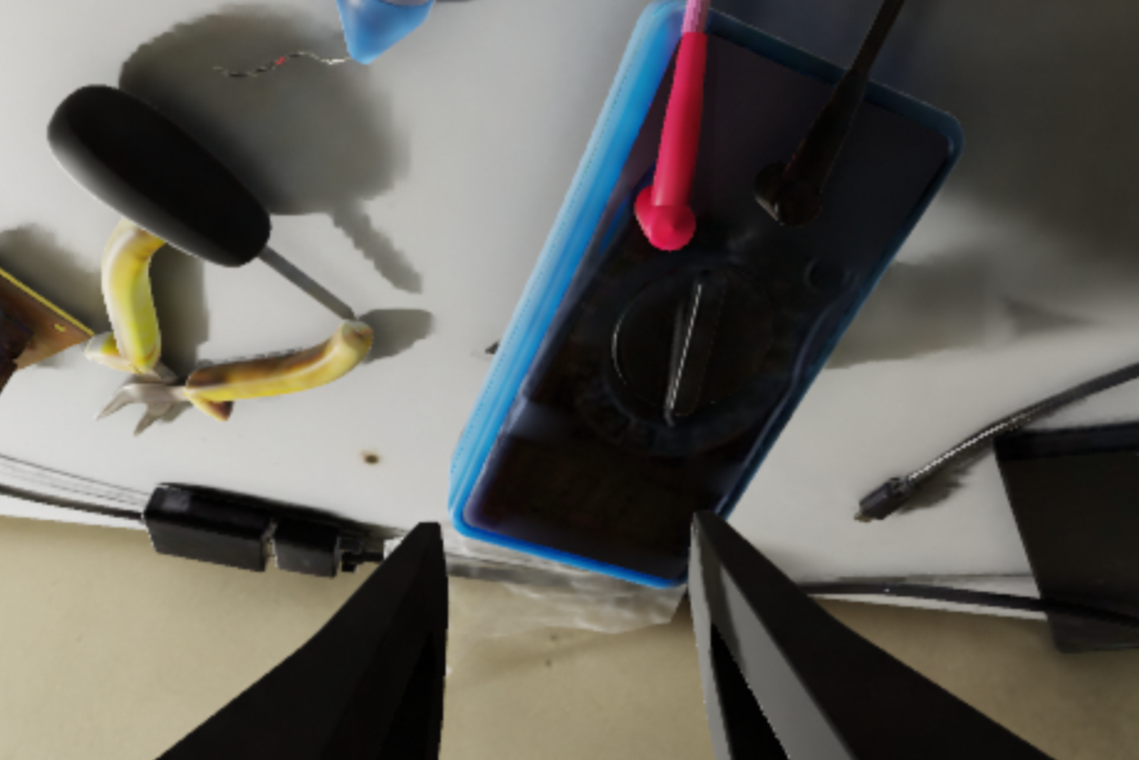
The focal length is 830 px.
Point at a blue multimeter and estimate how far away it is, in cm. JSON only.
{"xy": [736, 159], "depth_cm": 15.6}
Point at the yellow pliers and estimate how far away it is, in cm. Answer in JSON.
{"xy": [117, 283], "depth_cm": 23.7}
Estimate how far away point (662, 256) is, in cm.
16.4
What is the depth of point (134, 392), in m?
0.28
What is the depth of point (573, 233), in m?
0.16
